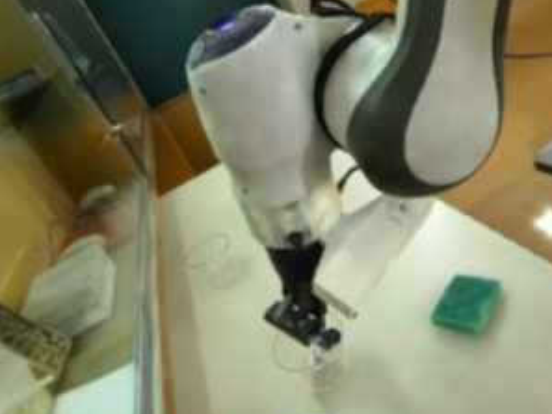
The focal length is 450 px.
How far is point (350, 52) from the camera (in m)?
0.305
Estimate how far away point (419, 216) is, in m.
0.379
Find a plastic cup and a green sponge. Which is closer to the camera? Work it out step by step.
Plastic cup: at (203, 258), depth: about 91.0 cm
Green sponge: at (469, 297), depth: about 57.5 cm
Compare the depths: 57.5 < 91.0
Answer: green sponge
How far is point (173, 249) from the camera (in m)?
1.115
